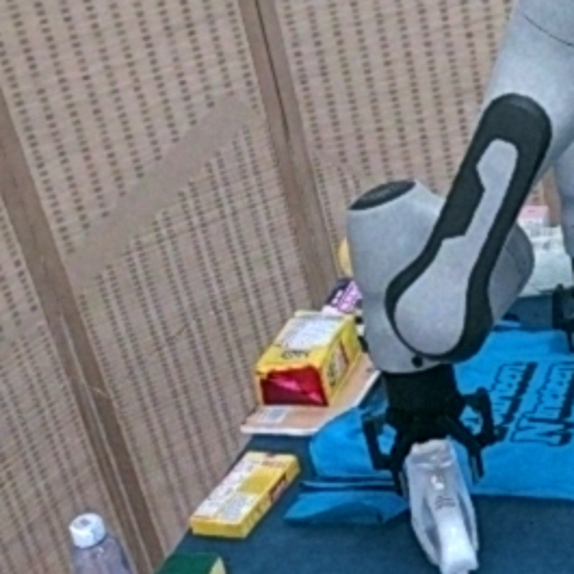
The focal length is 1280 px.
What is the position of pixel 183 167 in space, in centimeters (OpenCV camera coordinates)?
(-18.5, -21.3, 238.2)

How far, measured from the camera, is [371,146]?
8.102 ft

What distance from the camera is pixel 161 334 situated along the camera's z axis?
2.45 metres

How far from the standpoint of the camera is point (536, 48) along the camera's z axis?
103.8 centimetres

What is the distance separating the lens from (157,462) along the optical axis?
251.7 centimetres

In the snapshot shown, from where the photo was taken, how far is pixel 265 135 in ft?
7.98

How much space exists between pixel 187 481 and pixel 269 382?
852mm

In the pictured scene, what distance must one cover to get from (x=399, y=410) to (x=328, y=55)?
3.987 ft

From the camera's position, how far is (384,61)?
2.41 meters

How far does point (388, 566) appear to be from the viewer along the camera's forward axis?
1.41m

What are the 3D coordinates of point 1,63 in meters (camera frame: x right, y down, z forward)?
(-0.465, -0.362, 2.205)

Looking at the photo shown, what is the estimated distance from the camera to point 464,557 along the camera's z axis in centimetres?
128.6
